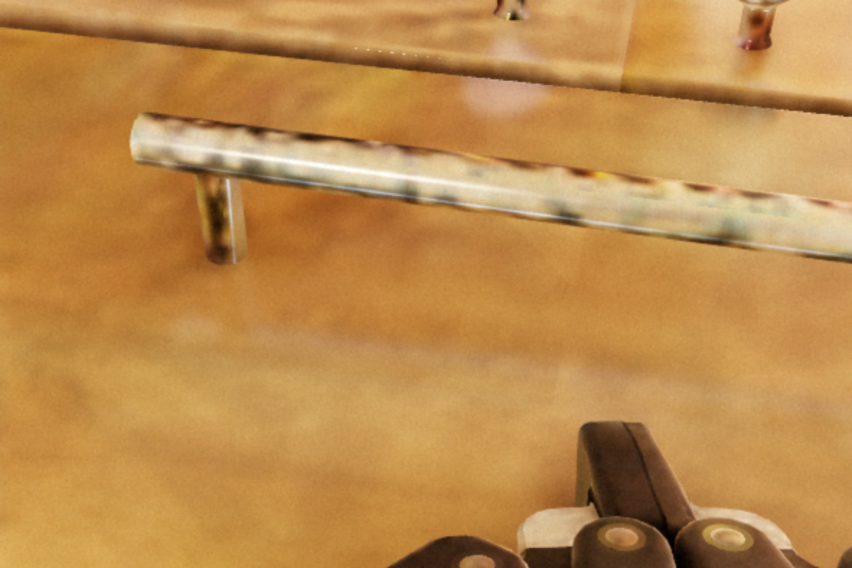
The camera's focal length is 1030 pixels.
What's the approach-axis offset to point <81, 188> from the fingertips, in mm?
~103 millimetres
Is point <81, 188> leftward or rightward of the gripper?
left
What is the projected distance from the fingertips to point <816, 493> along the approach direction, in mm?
~7 millimetres
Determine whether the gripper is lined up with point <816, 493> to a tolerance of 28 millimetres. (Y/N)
N
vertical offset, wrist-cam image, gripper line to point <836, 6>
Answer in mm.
75 millimetres up
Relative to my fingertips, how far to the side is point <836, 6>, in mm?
116 millimetres right
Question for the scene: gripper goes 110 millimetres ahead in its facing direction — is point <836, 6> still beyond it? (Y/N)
Y
